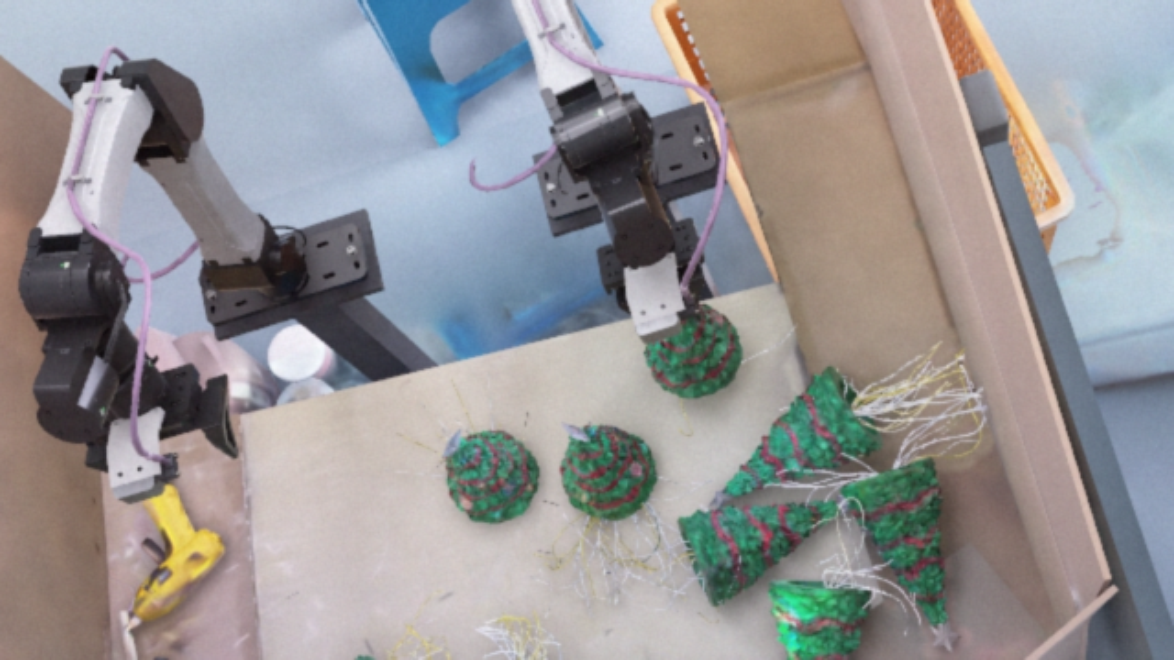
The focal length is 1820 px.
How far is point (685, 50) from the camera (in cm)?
277.0
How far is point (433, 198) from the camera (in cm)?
295.4
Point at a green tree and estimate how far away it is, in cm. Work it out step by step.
Position in the image: (608, 483)
Edges: (568, 497), (650, 453)
Size in pixels = √((650 − 568)² + (497 − 453)²) = 93 px
Actual size ≈ 10.2 cm
Distance = focal length × actual size ÷ size in pixels = 1820 × 10.2 ÷ 93 = 199.6 cm
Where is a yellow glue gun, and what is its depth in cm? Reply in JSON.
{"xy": [162, 593], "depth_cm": 204.5}
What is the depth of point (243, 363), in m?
2.860
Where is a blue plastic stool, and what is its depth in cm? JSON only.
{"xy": [443, 101], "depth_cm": 288.0}
